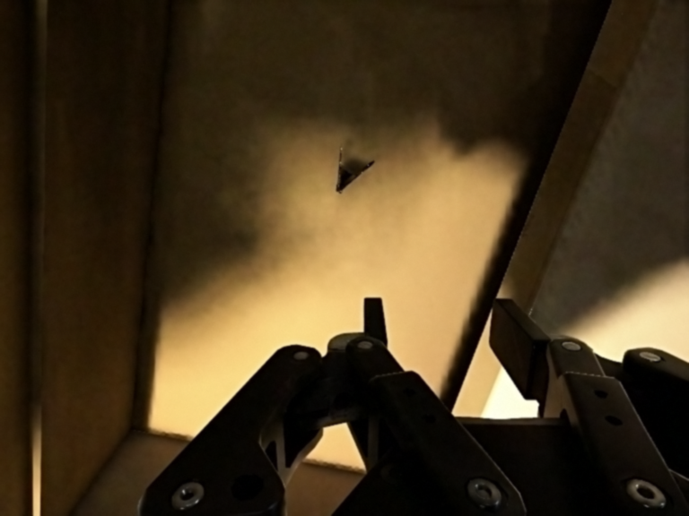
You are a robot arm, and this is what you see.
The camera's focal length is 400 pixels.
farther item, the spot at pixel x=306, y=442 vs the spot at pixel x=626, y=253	The spot at pixel x=626, y=253
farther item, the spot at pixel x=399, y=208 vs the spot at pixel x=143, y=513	The spot at pixel x=399, y=208
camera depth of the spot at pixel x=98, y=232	307 mm
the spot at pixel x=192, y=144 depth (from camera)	373 mm
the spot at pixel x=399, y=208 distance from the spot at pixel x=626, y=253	230 mm
